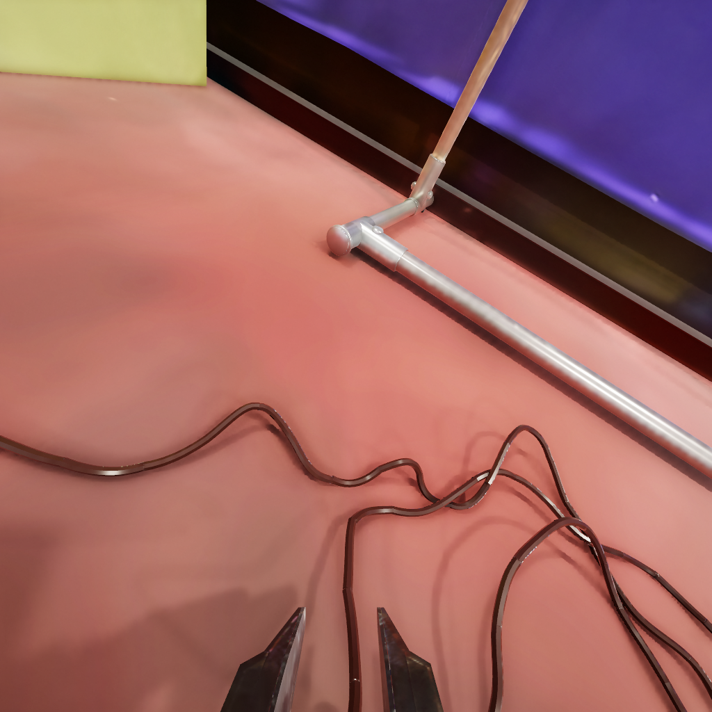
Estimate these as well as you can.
How far away from the viewer does the dark brown jump rope seen at column 594, row 545 sit in centimetres?
Answer:
19.5 centimetres.
the silver tube rack seen at column 656, row 427 vs the spot at pixel column 382, row 626, which is further away
Answer:
The silver tube rack seen at column 656, row 427.
Measure the silver tube rack seen at column 656, row 427 to the dark brown jump rope seen at column 594, row 545, straight line. Give it in centimetres.
Answer:
19.2 centimetres.
is the spot at pixel column 517, row 601 nearer to camera compared to the spot at pixel column 488, row 138
Answer:
Yes.
What's the depth to the spot at pixel column 186, row 184 in centimetres?
Answer:
34.4 centimetres.
Which has more distance from the camera: the spot at pixel column 168, row 647 or the spot at pixel column 658, row 601?
Answer:
The spot at pixel column 658, row 601.
